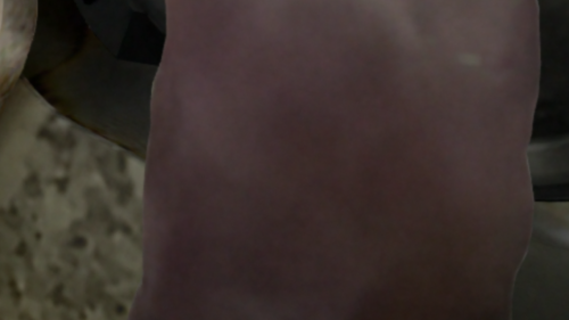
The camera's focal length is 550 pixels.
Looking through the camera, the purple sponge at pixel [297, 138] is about 9.0 centimetres away.
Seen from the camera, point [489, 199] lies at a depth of 9.1 centimetres.
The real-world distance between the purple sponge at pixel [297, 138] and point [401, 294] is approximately 3.2 centimetres.
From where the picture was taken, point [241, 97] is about 8.9 centimetres away.
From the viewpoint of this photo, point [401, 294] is 9.5 centimetres away.
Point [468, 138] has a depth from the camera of 9.0 centimetres.
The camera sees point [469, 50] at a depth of 8.8 centimetres.
